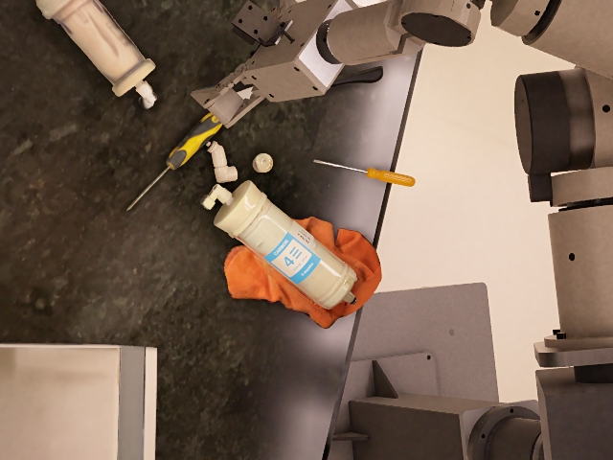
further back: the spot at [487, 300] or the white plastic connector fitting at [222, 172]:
spot at [487, 300]
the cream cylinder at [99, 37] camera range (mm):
1107
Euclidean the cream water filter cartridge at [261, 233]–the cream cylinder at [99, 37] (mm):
273
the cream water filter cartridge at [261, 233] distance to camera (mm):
1158
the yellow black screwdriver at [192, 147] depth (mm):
1173
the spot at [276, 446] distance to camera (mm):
1202
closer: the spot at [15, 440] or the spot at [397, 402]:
spot at [15, 440]
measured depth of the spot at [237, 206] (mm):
1143
